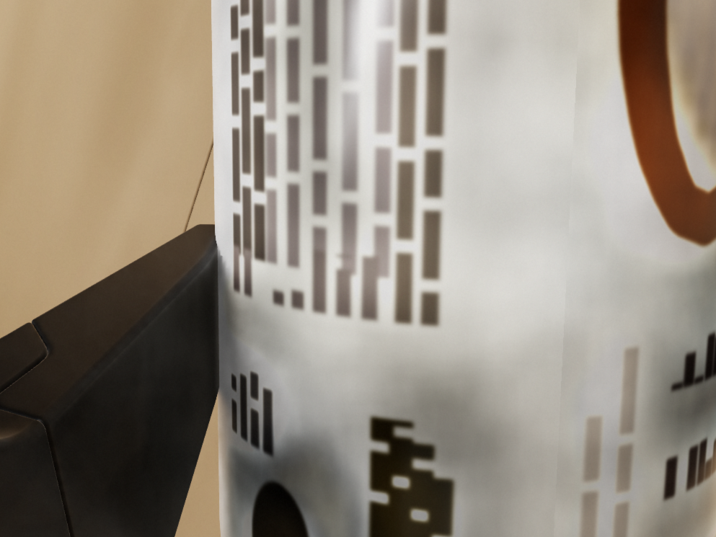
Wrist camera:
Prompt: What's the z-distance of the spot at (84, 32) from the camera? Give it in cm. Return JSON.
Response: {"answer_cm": 20.3}

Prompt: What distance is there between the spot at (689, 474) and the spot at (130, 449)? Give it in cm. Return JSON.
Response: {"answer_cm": 5.7}

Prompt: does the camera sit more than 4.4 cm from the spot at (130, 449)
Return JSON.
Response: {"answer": true}

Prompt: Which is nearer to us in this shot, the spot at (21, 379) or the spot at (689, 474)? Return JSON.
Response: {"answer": "spot at (21, 379)"}

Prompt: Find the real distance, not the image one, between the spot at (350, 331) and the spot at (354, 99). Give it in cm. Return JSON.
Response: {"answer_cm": 2.2}

